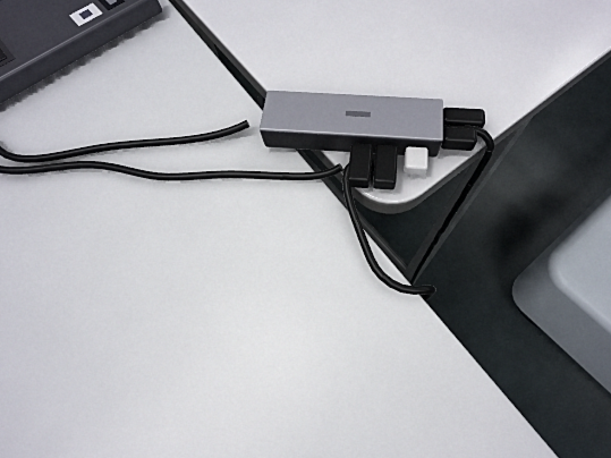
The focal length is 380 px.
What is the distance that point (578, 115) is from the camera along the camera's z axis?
1.13 meters

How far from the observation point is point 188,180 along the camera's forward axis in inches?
10.44

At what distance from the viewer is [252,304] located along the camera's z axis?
0.22 m

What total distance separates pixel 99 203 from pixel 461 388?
25.2 centimetres

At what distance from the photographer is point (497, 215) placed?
40.13 inches

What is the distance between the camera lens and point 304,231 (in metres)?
0.24

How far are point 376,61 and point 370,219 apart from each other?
31.09 inches

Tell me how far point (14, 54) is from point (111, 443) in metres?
0.28

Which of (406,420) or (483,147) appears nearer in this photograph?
(406,420)

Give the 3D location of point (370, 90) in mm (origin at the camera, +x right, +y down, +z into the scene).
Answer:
(49, -100, 278)

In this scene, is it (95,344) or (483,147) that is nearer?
(95,344)

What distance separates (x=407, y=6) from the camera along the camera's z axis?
1.020ft

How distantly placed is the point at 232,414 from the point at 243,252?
93 millimetres

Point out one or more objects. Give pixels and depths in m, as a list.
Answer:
- usb hub [327,129]: 0.243 m

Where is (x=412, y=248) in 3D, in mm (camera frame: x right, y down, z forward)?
(297, 57, 1008)

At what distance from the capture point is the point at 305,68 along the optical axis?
29.3cm

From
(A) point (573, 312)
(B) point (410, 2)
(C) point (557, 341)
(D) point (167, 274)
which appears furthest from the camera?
(C) point (557, 341)

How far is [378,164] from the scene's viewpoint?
0.23 meters
